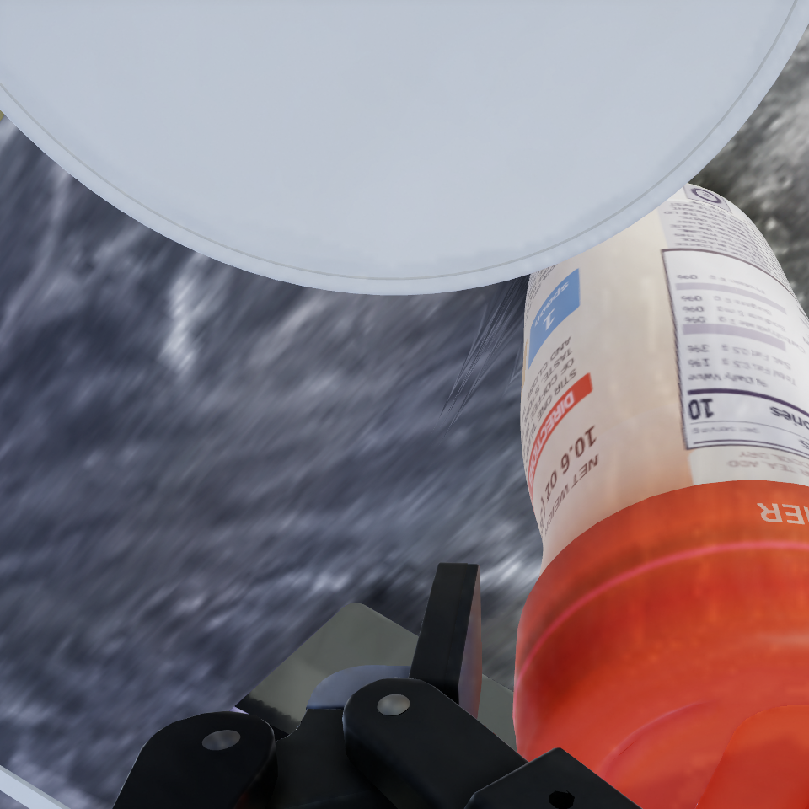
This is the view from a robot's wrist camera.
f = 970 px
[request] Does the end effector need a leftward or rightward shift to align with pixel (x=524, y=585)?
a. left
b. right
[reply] a
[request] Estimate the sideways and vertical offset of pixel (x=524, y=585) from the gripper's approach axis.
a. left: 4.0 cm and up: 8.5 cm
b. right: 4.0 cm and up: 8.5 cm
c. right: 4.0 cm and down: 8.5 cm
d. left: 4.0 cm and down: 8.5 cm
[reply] d
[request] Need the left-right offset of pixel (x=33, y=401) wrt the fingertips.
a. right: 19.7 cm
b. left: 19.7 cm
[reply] b
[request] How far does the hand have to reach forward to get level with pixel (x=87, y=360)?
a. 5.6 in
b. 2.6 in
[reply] a
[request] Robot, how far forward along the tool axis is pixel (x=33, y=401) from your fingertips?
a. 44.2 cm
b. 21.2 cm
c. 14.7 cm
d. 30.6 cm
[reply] c
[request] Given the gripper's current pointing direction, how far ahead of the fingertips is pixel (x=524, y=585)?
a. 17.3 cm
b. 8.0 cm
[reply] a
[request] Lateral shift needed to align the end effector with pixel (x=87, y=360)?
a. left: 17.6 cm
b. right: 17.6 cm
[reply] a
